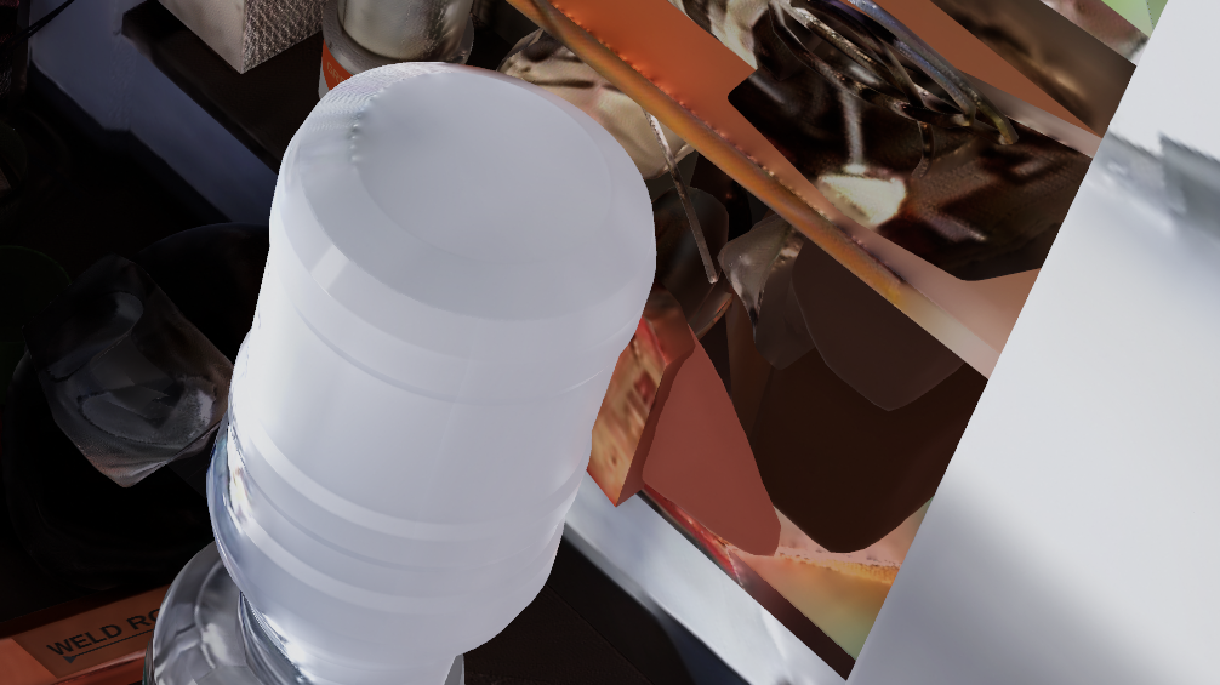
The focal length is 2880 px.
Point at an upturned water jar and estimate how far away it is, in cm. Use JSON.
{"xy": [480, 292], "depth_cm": 164.6}
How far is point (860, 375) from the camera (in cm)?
198.1
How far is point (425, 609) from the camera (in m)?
1.823
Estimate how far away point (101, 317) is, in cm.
224.3
